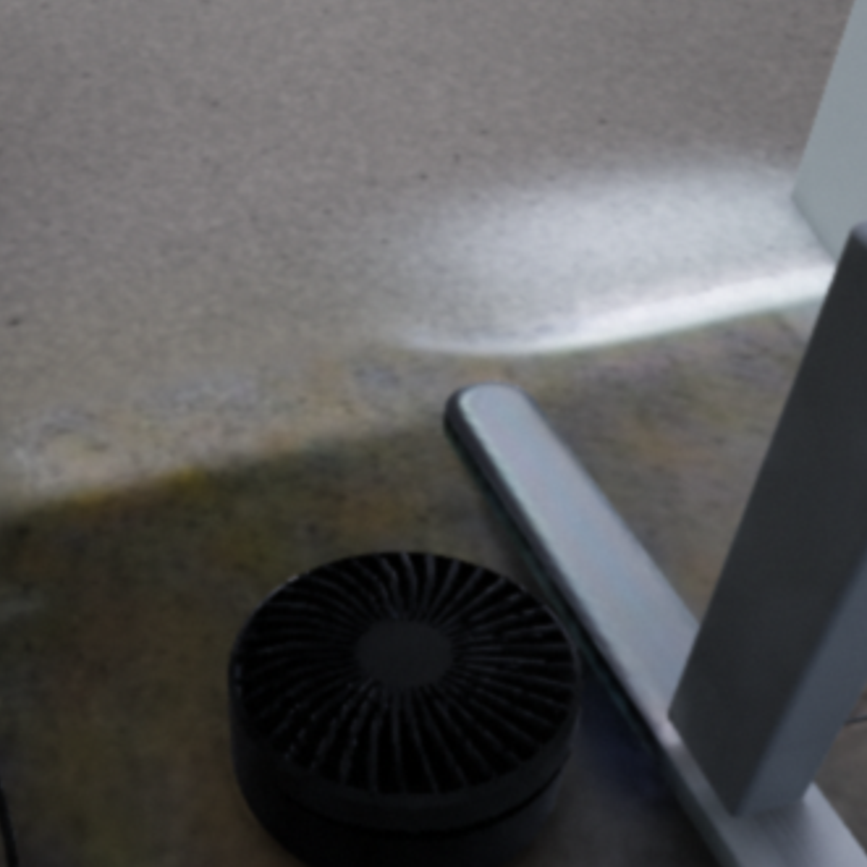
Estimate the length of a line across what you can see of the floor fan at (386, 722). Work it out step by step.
True size ≈ 19.6 cm
Opposite edges: (230, 722), (578, 722)
Size in pixels = 578 - 230 = 348 px
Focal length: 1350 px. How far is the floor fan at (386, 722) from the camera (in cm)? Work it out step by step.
Distance = focal length × true size / size in pixels = 1350 × 19.6 / 348 = 76.0 cm
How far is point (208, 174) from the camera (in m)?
1.28
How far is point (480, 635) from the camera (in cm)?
83.1
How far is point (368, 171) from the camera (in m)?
1.28
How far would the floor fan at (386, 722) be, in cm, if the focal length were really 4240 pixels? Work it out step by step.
Distance = focal length × true size / size in pixels = 4240 × 19.6 / 348 = 238.8 cm
